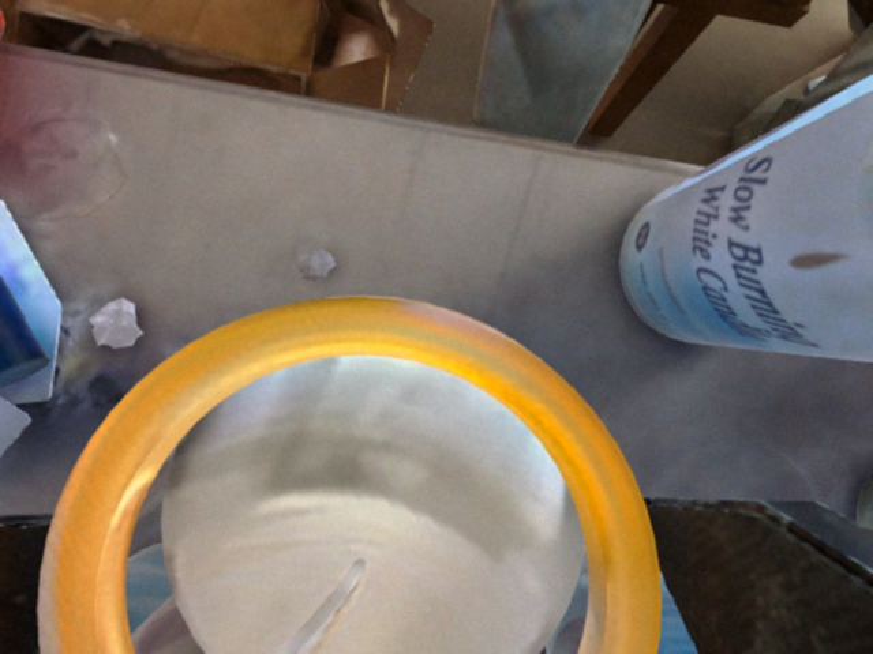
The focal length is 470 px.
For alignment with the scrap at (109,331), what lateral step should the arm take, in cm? Left: 12.3 cm
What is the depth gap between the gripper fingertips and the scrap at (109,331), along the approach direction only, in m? 0.114 m
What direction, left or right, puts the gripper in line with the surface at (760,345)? Right
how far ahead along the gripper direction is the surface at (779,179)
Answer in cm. 3.1 cm
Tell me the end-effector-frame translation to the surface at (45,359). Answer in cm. Left: 14.6 cm, up: 1.2 cm, forward: 11.0 cm
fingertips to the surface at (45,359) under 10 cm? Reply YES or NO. NO
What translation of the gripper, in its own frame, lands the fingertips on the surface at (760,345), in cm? Right: 10.5 cm, up: 2.2 cm, forward: 6.3 cm
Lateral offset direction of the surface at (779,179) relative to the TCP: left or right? Right
